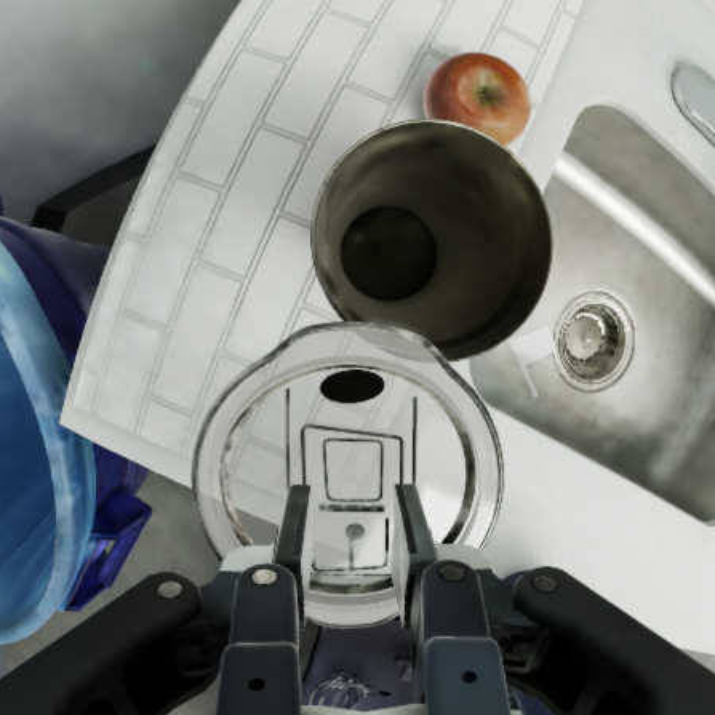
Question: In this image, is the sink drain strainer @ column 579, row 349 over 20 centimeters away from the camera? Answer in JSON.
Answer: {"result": true}

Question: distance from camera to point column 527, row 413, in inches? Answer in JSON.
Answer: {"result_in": 18.5}

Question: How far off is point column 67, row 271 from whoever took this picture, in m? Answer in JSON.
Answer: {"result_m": 0.447}

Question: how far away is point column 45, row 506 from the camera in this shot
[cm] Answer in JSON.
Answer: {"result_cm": 66.0}

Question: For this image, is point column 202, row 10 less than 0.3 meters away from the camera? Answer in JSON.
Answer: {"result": false}

